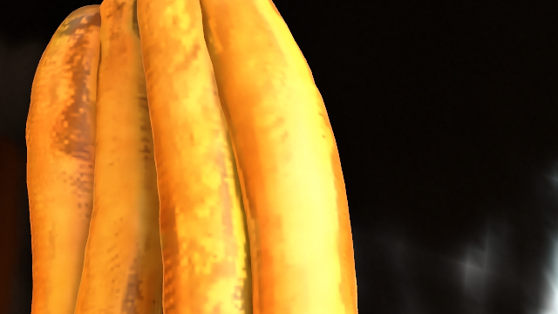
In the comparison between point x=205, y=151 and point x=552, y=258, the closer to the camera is point x=205, y=151.
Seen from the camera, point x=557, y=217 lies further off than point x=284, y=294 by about 65 mm.
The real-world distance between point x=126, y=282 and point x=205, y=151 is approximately 63 mm.
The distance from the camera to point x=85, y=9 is 262 mm.
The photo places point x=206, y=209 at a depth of 191 mm.
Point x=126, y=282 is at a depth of 219 mm.
